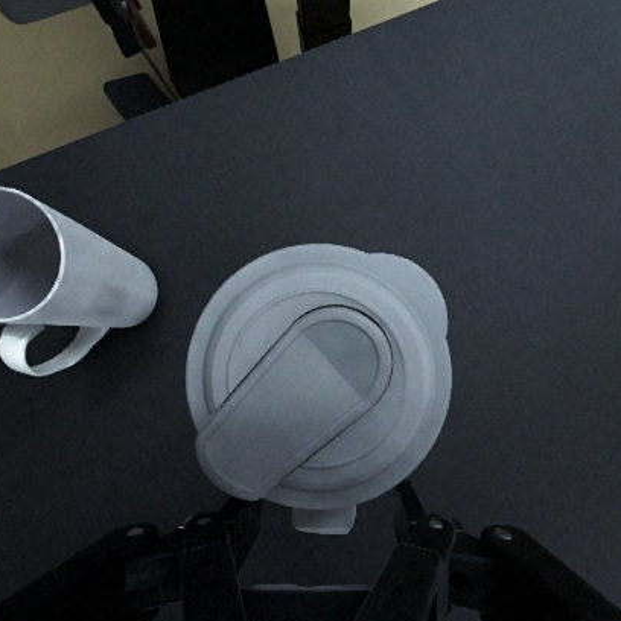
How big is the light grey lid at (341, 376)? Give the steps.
Actual size ≈ 8.6 cm
Endpoints: (185, 376), (452, 376)
Apparent size = 452 − 185 = 267 px
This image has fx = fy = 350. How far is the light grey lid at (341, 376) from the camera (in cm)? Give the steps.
Depth = focal length × actual size ÷ apparent size = 350 × 8.6 ÷ 267 = 11.3 cm
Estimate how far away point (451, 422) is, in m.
0.348
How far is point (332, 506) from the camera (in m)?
0.114
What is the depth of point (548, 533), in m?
0.353
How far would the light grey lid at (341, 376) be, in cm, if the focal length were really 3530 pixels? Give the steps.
Depth = focal length × actual size ÷ apparent size = 3530 × 8.6 ÷ 267 = 113.7 cm
